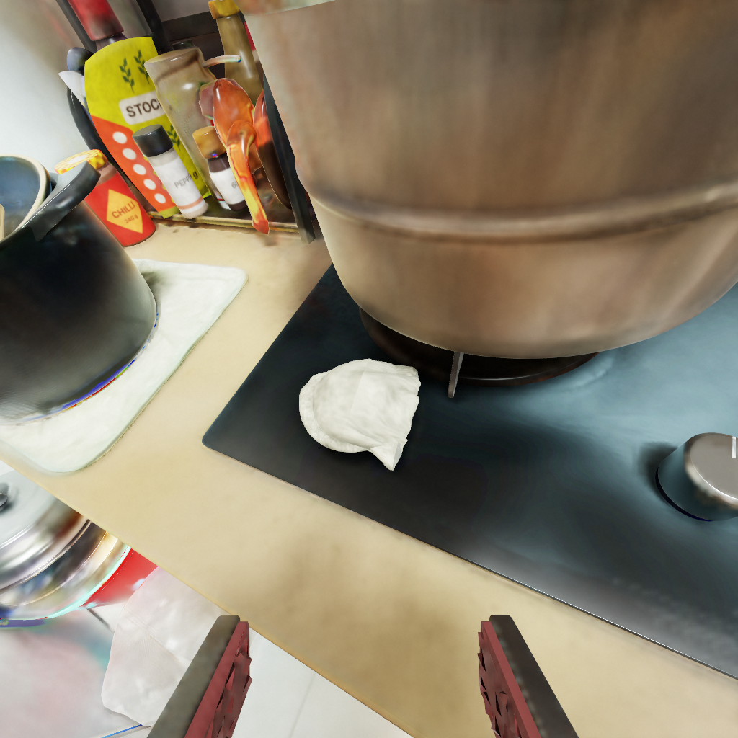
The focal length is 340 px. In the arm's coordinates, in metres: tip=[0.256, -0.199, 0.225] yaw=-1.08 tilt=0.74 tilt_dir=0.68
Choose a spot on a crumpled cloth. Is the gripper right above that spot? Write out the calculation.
Crumpled cloth: pixel (367, 394)
Where the gripper would land: (407, 636)
Offset right in the picture ≈ -0.014 m
Offset up in the picture ≈ 0.127 m
Picture right, in the arm's axes = (cos(yaw), sin(yaw)) = (cos(-1.08), sin(-1.08)) = (0.471, -0.882)
Picture up, in the arm's axes = (-sin(yaw), cos(yaw)) = (0.882, 0.471)
Move = offset right × picture right + offset up × picture up = -0.014 × (0.471, -0.882) + 0.127 × (0.882, 0.471) = (0.105, 0.072) m
Target = tip + move = (0.256, -0.199) + (0.105, 0.072) = (0.361, -0.127) m
Length of the move = √(0.105² + 0.072²) = 0.127 m
Lined up (within 0.02 m)? 0.127 ≥ 0.02, so no
